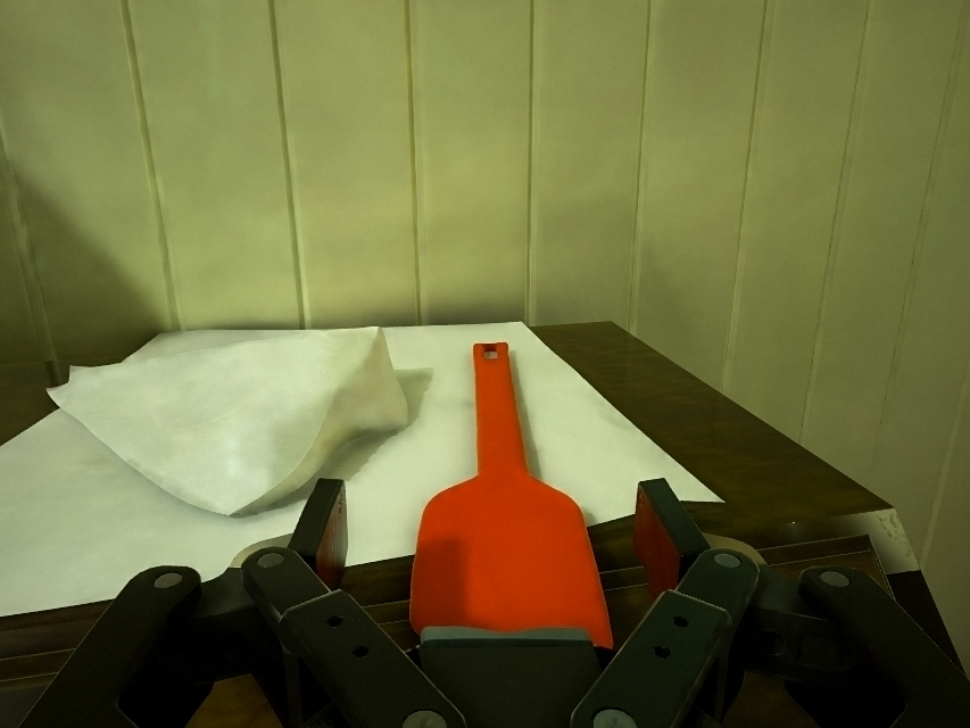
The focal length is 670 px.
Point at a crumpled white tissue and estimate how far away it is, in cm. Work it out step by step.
Pixel: (172, 419)
Edges: (108, 446), (406, 405)
Apparent size = √((406 - 108)² + (446 - 405)²) = 301 px
Real size ≈ 13.4 cm
Depth = focal length · real size / apparent size = 670 · 13.4 / 301 = 29.8 cm
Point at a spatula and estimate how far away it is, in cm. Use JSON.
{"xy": [464, 559], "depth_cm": 20.6}
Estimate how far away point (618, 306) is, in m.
0.520
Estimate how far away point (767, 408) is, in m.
0.580
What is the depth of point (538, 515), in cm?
22.6
